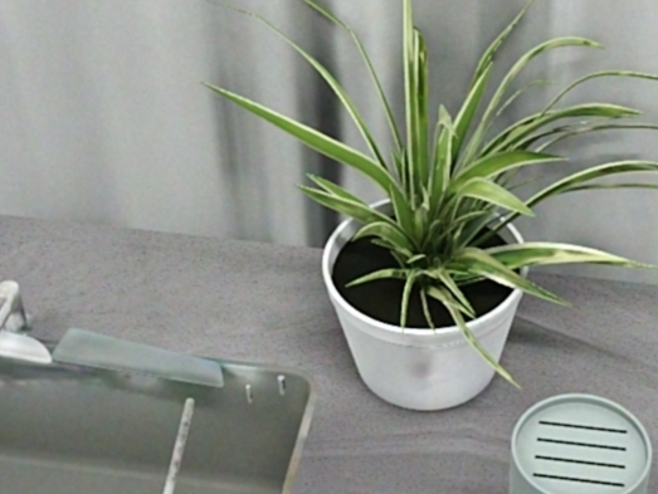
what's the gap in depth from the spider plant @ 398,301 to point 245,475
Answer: 220 millimeters
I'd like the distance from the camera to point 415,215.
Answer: 1170 millimeters
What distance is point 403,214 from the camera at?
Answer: 1166 millimeters
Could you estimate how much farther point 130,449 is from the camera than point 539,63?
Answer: 212 millimeters
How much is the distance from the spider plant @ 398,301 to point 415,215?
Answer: 80 millimeters
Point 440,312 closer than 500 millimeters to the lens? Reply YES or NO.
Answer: NO
